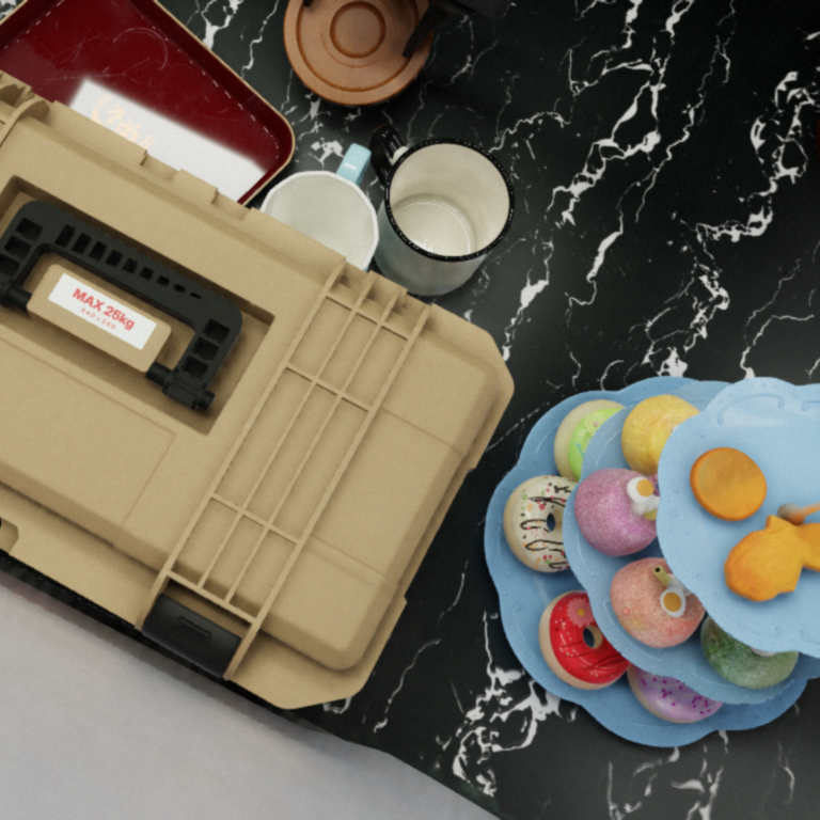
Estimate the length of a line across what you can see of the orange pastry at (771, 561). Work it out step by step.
True span ≈ 4.6 cm
Opposite edges: (771, 514), (771, 598)
Span in pixels = 598 - 514 = 84 px
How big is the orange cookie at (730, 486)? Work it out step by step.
True span ≈ 4.2 cm
Opposite edges: (699, 455), (755, 511)
Span in pixels = √((755 - 699)² + (511 - 455)²) = 79 px
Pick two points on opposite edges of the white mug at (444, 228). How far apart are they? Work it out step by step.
True span ≈ 11.8 cm
Opposite edges: (440, 137), (447, 292)
Span in pixels = √((447 - 440)² + (292 - 137)²) = 155 px
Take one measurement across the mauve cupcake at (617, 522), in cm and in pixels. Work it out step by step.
True span ≈ 5.5 cm
Opposite edges: (617, 468), (617, 556)
Span in pixels = 556 - 468 = 88 px
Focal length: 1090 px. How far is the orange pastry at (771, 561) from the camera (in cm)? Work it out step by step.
Depth = focal length · true span / span in pixels = 1090 · 4.6 / 84 = 59.7 cm
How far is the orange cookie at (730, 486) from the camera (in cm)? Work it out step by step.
Depth = focal length · true span / span in pixels = 1090 · 4.2 / 79 = 57.9 cm
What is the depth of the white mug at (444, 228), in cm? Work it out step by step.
Depth = focal length · true span / span in pixels = 1090 · 11.8 / 155 = 83.0 cm
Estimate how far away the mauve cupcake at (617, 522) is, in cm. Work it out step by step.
Depth = focal length · true span / span in pixels = 1090 · 5.5 / 88 = 68.1 cm
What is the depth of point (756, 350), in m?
0.843
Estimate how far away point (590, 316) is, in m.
0.842
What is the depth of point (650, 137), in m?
0.874
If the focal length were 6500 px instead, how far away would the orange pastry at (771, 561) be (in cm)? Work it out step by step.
Depth = focal length · true span / span in pixels = 6500 · 4.6 / 84 = 356.0 cm
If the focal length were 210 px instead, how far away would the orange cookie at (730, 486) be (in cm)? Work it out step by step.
Depth = focal length · true span / span in pixels = 210 · 4.2 / 79 = 11.2 cm
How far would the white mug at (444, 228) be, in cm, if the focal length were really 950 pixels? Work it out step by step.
Depth = focal length · true span / span in pixels = 950 · 11.8 / 155 = 72.3 cm
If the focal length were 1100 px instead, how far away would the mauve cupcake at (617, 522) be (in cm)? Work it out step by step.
Depth = focal length · true span / span in pixels = 1100 · 5.5 / 88 = 68.8 cm
